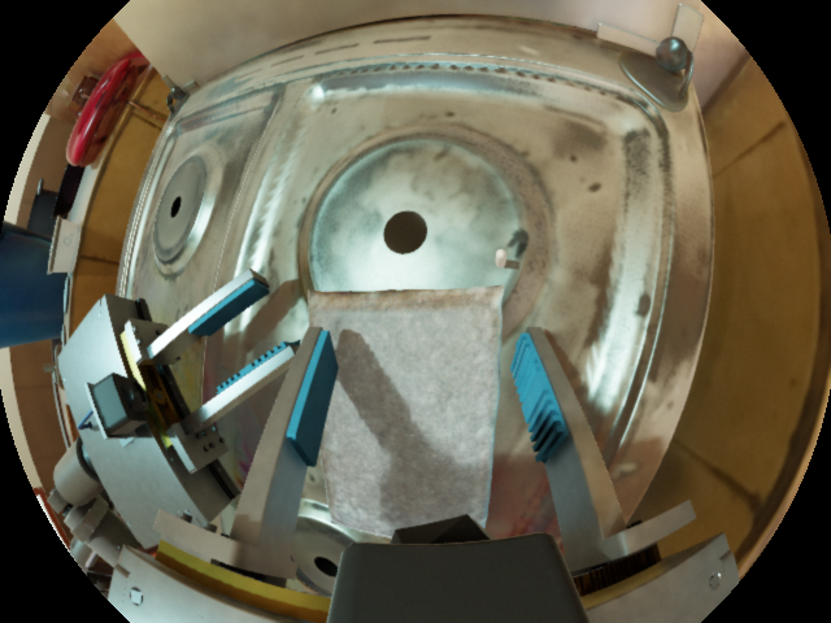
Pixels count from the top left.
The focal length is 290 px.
the spot at pixel column 557, row 16 forward separation from the fingertips along the gripper's axis (centimetres)	9.4
the spot at pixel column 294, row 8 depth along approach from fingertips (centimetres)	14.7
the spot at pixel column 294, row 8 L/R of the fingertips	left
the spot at pixel column 216, row 69 from gripper fingertips (centimetres)	34.9
the spot at pixel column 557, row 16 left/right of gripper	right
